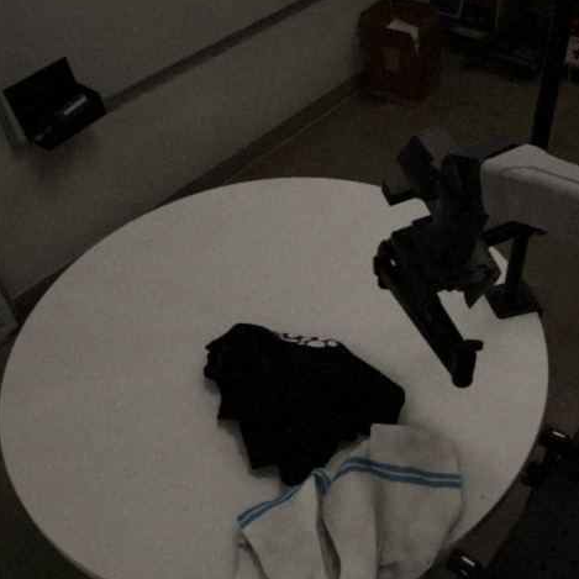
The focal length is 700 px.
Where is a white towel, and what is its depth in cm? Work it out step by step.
Pixel: (299, 553)
Edges: (244, 511), (461, 511)
Size in the image = 461 − 244 = 217 px
True size ≈ 28.9 cm
Distance = focal length × true size / size in the image = 700 × 28.9 / 217 = 93.2 cm
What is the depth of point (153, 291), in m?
1.270
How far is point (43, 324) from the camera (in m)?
1.213
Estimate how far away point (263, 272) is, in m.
1.308
